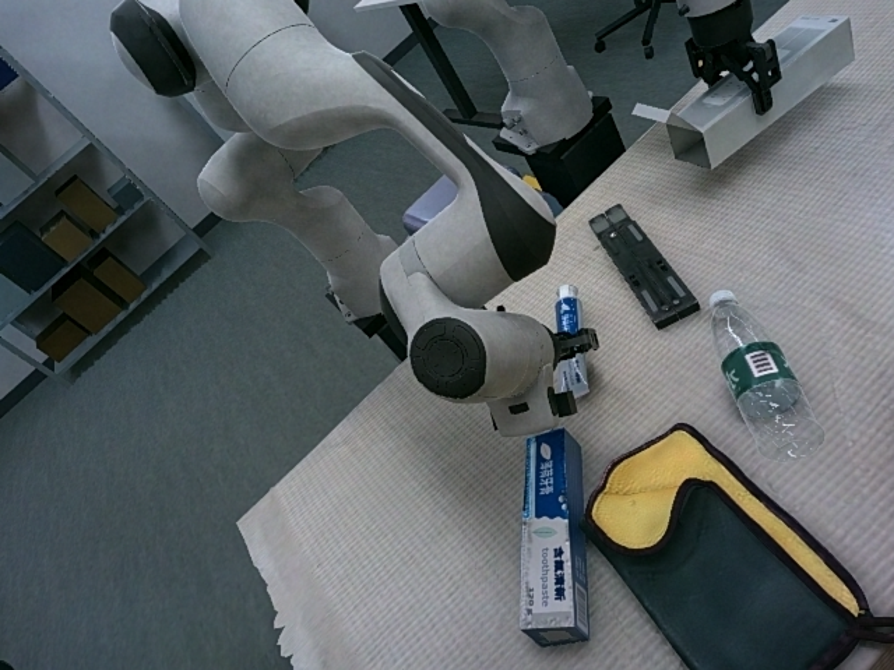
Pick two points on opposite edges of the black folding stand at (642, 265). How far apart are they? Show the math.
Actual size ≈ 6.0 cm
Opposite edges: (624, 278), (660, 254)
Apparent size = √((660 - 624)² + (278 - 254)²) = 43 px
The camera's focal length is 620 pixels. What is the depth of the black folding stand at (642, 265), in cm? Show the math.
Depth = focal length × actual size / apparent size = 620 × 6.0 / 43 = 86.5 cm
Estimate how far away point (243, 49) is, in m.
0.548
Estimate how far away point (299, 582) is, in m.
0.853
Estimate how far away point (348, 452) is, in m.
0.974
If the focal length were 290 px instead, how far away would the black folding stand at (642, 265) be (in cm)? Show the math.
Depth = focal length × actual size / apparent size = 290 × 6.0 / 43 = 40.5 cm
